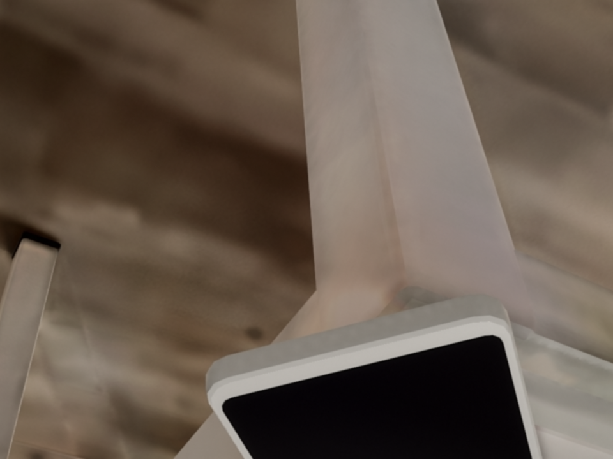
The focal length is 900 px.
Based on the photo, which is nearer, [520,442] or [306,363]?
[306,363]

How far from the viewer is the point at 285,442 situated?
240 millimetres

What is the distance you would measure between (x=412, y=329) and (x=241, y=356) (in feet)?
0.144

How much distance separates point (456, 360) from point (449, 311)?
1.4cm

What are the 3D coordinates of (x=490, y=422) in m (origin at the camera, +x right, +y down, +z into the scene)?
(0.049, 0.051, 0.238)

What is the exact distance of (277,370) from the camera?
221mm

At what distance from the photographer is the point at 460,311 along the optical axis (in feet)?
0.696

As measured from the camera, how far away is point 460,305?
0.214 metres

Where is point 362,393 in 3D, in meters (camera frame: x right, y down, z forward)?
(0.014, 0.042, 0.227)

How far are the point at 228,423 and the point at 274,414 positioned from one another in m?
0.013

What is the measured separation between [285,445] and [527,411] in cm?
6.5

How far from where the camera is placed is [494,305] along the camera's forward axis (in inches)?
8.40

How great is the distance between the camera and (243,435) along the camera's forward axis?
0.779 ft

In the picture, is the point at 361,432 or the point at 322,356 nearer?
the point at 322,356

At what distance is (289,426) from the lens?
236mm

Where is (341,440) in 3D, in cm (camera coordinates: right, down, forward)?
(1.0, 5.7, 24.1)

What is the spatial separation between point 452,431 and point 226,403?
0.202 feet

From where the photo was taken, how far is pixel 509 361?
8.72 inches

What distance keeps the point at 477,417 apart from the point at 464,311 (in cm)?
3.9

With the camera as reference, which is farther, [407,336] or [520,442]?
[520,442]

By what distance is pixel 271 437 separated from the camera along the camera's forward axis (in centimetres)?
23.9
